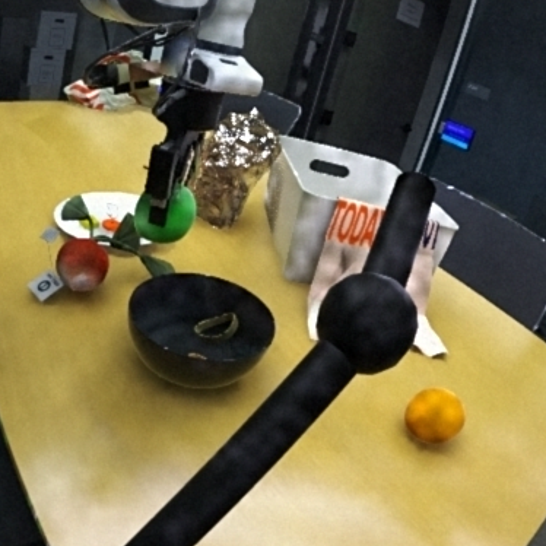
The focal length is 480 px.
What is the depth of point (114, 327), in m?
0.581
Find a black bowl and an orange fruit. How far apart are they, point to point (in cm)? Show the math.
Black bowl: pixel (178, 297), depth ≈ 61.3 cm
Orange fruit: pixel (428, 410), depth ≈ 50.6 cm
Difference in the image plane ≈ 32.2 cm
Depth difference = 61.3 - 50.6 = 10.7 cm
Straight-line distance = √(difference in the image plane² + depth difference²) = √(32.2² + 10.7²) = 33.9 cm
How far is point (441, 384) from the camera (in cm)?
63.9
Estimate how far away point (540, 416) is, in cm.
62.0
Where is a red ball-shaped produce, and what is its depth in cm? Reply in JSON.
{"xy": [81, 256], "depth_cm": 58.0}
